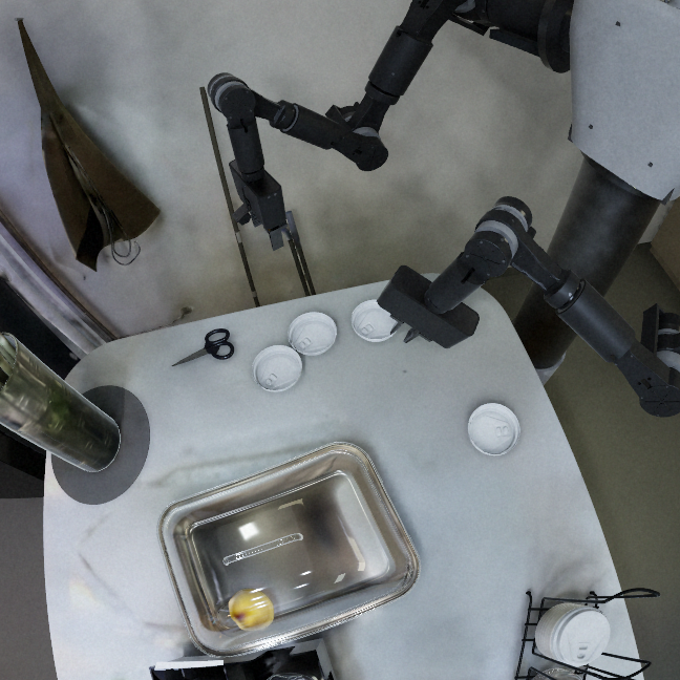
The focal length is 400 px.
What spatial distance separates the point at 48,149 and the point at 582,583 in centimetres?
168.9

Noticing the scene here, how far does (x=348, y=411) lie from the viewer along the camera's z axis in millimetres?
677

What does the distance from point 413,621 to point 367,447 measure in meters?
0.30

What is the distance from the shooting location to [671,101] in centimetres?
30.4

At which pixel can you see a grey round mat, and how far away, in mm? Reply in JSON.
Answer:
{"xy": [117, 399], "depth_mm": 707}

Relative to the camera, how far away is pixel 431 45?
0.59 meters

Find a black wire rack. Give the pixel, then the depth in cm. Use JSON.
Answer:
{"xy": [601, 597], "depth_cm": 40.4}

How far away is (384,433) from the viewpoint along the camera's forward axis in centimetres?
65.2

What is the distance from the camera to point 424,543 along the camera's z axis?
55.0 cm

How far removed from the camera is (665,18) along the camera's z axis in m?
0.24

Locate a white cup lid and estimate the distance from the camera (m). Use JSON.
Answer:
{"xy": [503, 429], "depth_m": 0.635}

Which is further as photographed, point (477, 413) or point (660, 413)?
point (477, 413)

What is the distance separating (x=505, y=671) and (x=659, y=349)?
21.02 inches

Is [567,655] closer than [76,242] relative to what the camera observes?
Yes

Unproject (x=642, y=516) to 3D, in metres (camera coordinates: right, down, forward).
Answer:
(1.407, 0.847, 1.356)

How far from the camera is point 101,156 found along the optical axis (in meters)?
1.05

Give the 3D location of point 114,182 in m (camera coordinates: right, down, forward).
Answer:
(-0.769, -0.529, 1.129)

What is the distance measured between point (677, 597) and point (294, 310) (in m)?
2.12

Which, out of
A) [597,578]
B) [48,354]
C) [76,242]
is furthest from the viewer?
[48,354]

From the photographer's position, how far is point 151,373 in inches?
29.10
